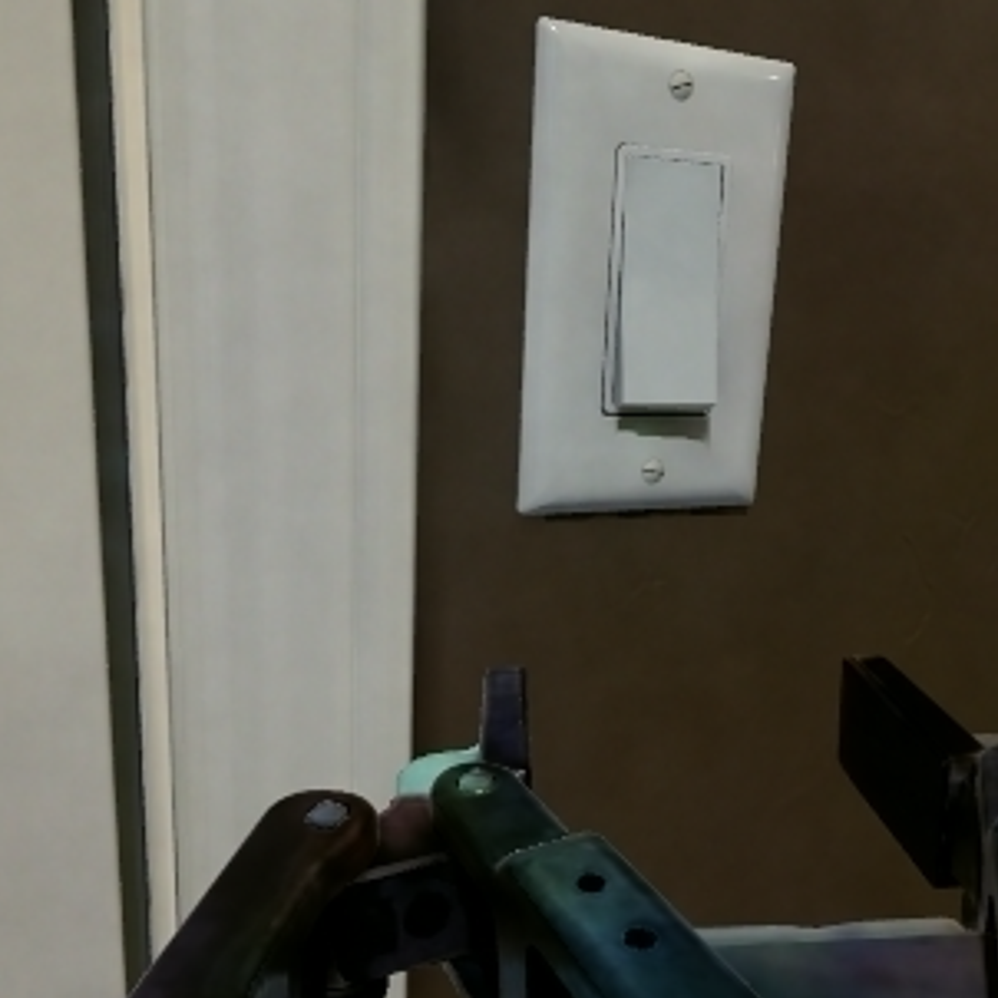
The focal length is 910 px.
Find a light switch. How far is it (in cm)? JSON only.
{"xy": [675, 242], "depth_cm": 23.2}
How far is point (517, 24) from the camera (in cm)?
21.3
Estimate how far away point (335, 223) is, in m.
0.194
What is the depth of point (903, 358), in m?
0.279
